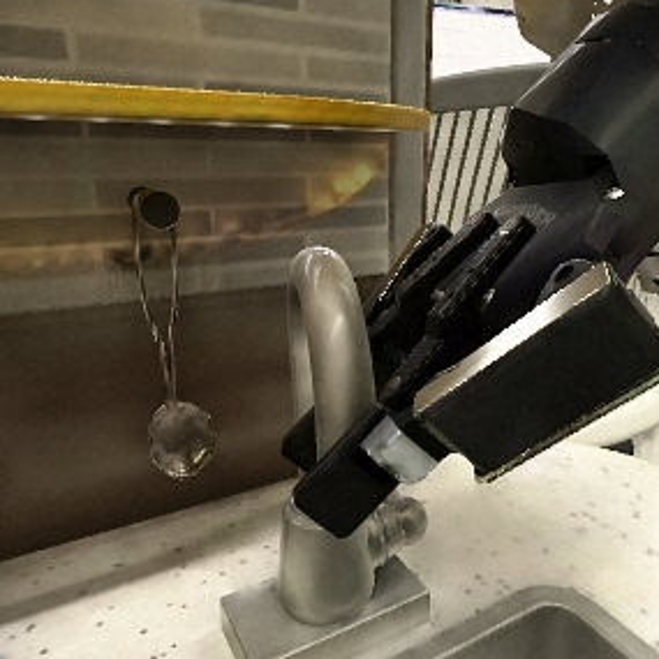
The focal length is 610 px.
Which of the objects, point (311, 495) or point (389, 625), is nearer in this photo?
point (311, 495)

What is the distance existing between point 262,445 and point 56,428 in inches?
4.77

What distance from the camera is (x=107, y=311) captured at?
359mm

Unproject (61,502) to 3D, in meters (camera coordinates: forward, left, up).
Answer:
(0.378, 0.149, -0.099)

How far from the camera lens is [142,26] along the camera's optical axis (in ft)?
1.002

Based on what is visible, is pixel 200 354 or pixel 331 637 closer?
pixel 331 637

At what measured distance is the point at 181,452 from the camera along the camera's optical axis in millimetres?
340

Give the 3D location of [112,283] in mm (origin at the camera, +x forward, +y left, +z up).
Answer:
(332, 108, 23)

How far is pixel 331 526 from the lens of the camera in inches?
7.02

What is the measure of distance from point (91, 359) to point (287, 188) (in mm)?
144

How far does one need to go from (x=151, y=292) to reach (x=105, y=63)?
0.111m

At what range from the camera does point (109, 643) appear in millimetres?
309

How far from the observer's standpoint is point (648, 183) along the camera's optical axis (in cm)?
15.3

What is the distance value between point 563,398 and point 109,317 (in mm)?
282

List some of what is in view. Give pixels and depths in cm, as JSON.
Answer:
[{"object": "hanging utensil", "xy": [188, 447], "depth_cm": 34.3}, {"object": "tap lever", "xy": [403, 512], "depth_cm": 30.8}]

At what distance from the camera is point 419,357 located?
169mm

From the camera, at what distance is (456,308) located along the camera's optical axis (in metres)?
0.166

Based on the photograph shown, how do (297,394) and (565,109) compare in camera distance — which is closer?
(565,109)
